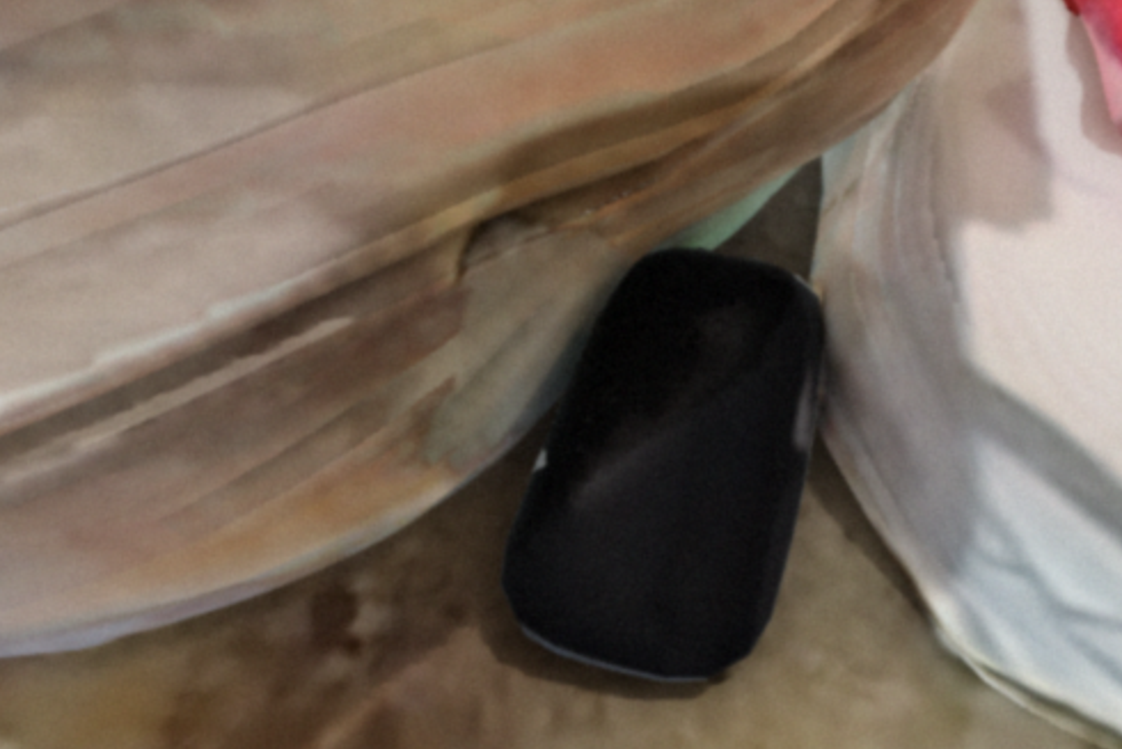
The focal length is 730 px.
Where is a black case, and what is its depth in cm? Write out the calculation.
Position in the image: (665, 475)
Endpoints: (552, 426), (801, 497)
Apparent size = sqrt((801 - 552)**2 + (497 - 426)**2) = 259 px
Physical size ~ 6.0 cm
Distance = focal length * physical size / apparent size = 730 * 6.0 / 259 = 16.9 cm
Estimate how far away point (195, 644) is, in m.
0.175
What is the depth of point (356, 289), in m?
0.077
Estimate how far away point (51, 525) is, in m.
0.072
